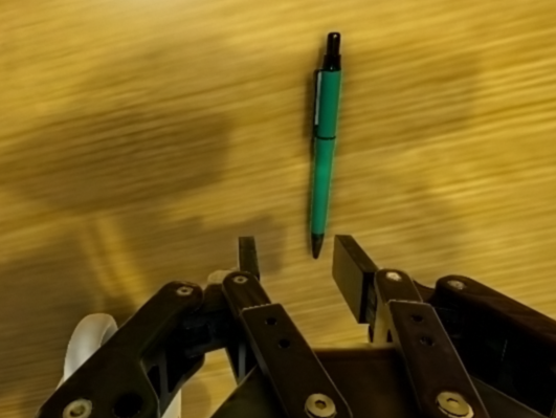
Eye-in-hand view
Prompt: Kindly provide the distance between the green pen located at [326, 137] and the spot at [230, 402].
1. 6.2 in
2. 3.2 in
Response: 1. 6.2 in

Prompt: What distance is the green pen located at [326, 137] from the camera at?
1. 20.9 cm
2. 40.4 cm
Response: 1. 20.9 cm

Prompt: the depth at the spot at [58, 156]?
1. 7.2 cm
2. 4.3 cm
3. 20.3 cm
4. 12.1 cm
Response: 3. 20.3 cm

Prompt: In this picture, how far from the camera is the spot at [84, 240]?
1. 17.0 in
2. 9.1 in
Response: 2. 9.1 in

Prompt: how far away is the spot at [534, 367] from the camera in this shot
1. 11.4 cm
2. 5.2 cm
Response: 1. 11.4 cm

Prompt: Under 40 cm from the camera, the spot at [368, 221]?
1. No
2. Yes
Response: 2. Yes

